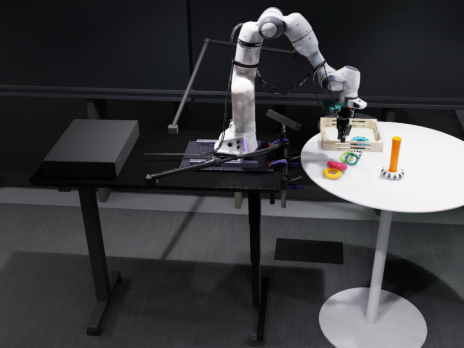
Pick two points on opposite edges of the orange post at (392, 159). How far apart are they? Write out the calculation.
Real size ≈ 19.3 cm
Edge pixels: (392, 137), (392, 178)
Size in pixels = 178 - 137 = 41 px
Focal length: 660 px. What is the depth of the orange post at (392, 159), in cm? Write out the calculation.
Distance from the camera = focal length × real size / size in pixels = 660 × 19.3 / 41 = 310.7 cm
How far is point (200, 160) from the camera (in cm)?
323.8
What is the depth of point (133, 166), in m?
3.290
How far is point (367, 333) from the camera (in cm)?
368.5
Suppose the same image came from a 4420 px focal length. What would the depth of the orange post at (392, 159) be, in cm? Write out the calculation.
Distance from the camera = focal length × real size / size in pixels = 4420 × 19.3 / 41 = 2080.6 cm
